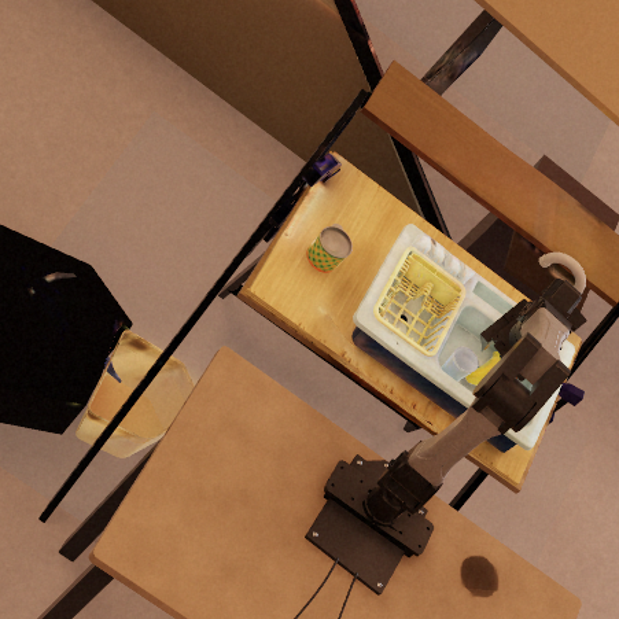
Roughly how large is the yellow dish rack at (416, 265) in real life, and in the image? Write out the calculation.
True size ≈ 13.6 cm
Edge pixels: (387, 282), (452, 320)
Size in pixels = √((452 - 387)² + (320 - 282)²) = 75 px
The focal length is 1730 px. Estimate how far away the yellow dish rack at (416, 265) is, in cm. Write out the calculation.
Depth = focal length · true size / size in pixels = 1730 · 13.6 / 75 = 313.7 cm
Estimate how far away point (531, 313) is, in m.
2.82
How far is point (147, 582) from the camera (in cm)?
262.7
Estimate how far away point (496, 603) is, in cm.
296.2
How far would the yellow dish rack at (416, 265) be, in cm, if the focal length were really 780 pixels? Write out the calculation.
Depth = focal length · true size / size in pixels = 780 · 13.6 / 75 = 141.4 cm
